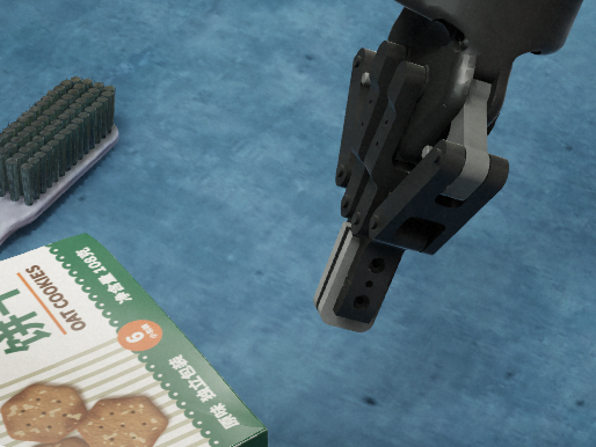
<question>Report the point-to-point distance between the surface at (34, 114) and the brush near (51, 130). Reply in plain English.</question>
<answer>Around 2.2 cm, point to point.</answer>
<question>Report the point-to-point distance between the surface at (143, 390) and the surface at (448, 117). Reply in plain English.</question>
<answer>Around 16.6 cm, point to point.</answer>
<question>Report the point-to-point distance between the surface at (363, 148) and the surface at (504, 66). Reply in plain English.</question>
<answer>Around 7.1 cm, point to point.</answer>
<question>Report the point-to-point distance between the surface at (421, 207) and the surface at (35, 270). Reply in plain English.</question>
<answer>Around 19.9 cm, point to point.</answer>
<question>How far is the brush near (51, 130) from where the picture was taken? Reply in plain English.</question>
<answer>Approximately 77.5 cm.</answer>
